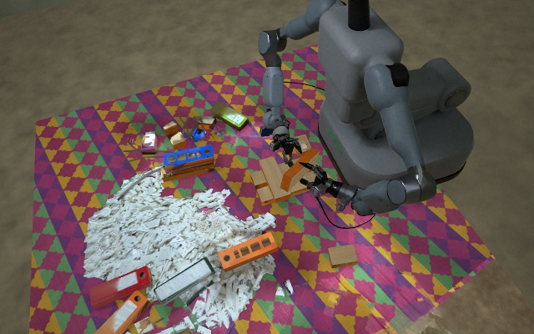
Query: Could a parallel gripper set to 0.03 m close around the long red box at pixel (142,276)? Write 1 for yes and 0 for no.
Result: 0
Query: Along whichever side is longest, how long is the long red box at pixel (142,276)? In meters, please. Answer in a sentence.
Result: It's 0.26 m long.
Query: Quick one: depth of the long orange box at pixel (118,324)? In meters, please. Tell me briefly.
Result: Around 1.49 m.
